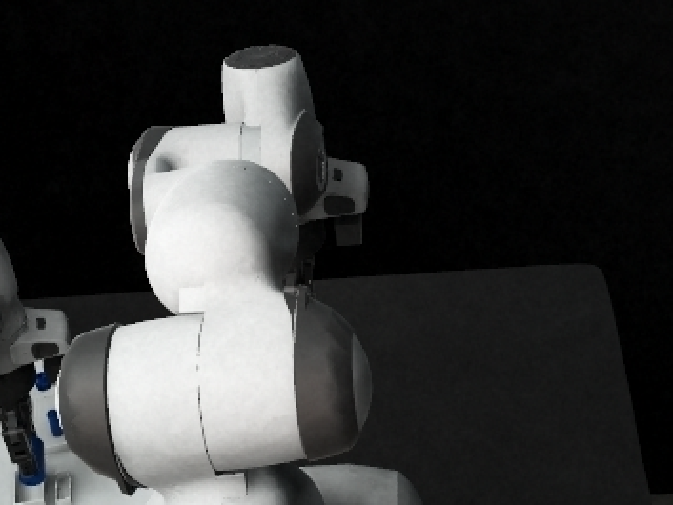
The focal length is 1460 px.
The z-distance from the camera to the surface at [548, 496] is 1.77 m.
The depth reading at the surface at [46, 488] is 1.86 m.
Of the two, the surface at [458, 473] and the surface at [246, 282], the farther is the surface at [458, 473].
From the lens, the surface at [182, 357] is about 0.97 m away.
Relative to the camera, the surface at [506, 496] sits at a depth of 1.78 m.
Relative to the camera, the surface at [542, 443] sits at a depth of 1.85 m.
